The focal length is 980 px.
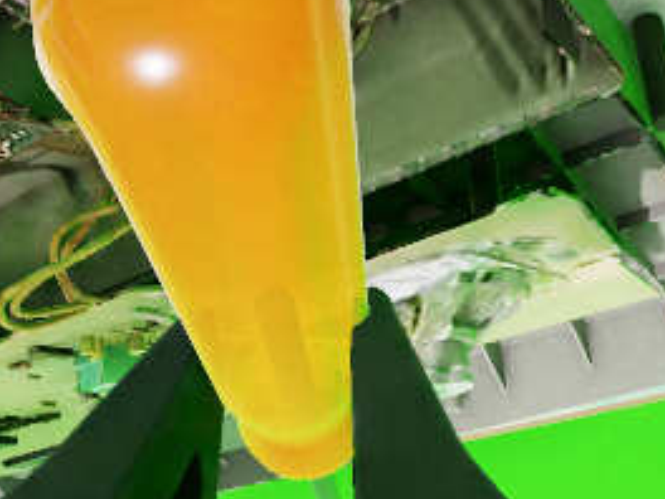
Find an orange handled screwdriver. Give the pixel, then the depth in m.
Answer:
[134, 18], 0.049 m

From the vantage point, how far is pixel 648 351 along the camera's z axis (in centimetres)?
47.4

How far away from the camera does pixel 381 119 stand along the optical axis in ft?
0.923

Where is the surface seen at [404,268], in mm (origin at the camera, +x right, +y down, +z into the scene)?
(22, 6, 296)

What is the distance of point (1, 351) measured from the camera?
32.0cm

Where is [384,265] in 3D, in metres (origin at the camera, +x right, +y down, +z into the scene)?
(0.016, 0.005, 0.297)

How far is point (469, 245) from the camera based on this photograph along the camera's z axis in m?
0.292

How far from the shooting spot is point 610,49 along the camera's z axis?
0.761 feet

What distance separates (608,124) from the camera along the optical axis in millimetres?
340

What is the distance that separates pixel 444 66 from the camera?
0.270 meters

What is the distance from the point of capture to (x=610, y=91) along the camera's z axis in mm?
243
